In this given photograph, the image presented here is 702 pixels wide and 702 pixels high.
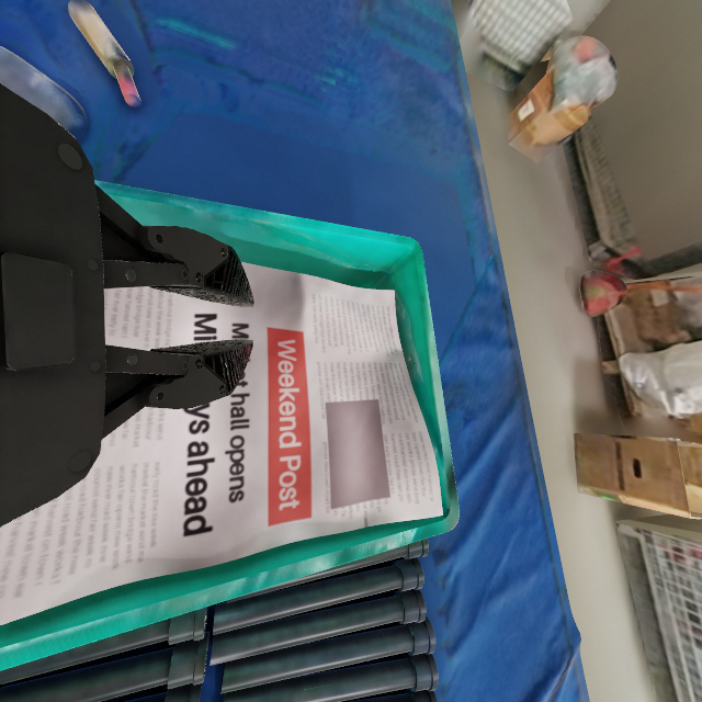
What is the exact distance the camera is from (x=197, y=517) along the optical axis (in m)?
0.196

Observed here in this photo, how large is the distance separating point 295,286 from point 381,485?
0.205 m

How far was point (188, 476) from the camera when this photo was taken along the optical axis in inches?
7.84

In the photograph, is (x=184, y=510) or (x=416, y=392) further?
(x=416, y=392)

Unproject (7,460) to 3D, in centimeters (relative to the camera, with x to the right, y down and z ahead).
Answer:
(-6.4, 2.0, 5.1)

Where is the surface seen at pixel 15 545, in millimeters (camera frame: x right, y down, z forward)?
(-195, 113, 160)

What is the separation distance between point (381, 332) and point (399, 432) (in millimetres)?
111

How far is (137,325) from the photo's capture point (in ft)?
0.694

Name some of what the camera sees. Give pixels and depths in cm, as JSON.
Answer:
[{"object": "beige cylinder", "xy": [114, 51], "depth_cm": 35.6}, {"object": "tube", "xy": [289, 597], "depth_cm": 30.8}]

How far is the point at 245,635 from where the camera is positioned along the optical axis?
0.288m

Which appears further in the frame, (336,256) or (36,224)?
(336,256)

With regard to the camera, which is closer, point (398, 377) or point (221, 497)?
point (221, 497)

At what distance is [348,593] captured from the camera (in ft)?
1.071

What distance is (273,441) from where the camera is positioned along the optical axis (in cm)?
22.3

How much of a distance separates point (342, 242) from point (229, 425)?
0.209 metres

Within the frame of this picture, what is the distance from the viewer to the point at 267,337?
23.9cm

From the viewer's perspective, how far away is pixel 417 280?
30.8 centimetres

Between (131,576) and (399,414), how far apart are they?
0.230 m
